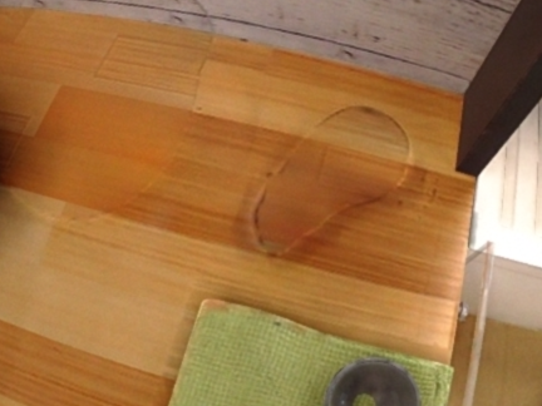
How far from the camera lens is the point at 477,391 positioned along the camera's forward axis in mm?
274

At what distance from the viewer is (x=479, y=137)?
19.2cm

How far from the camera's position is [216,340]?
0.18 m

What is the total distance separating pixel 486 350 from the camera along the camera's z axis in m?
0.29

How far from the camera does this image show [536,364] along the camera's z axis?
28.0 cm

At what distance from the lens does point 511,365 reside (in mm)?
281

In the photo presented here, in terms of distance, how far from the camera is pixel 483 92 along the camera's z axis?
20.1 centimetres

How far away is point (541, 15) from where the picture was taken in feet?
0.48
